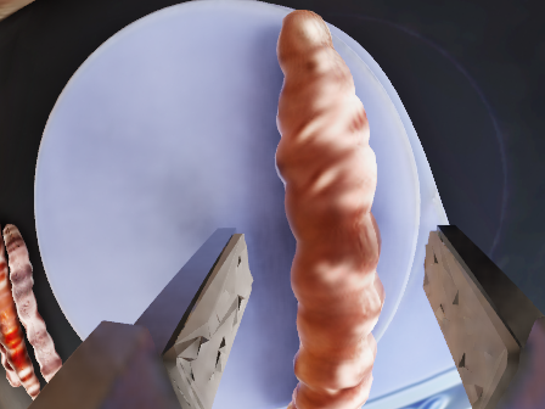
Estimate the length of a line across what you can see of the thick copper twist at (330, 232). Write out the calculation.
True size ≈ 1.9 cm
Opposite edges: (293, 234), (379, 231)
Apparent size = √((379 - 293)² + (234 - 231)²) = 86 px
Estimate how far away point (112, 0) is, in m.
0.111
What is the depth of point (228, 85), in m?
0.080
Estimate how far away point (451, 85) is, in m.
0.116
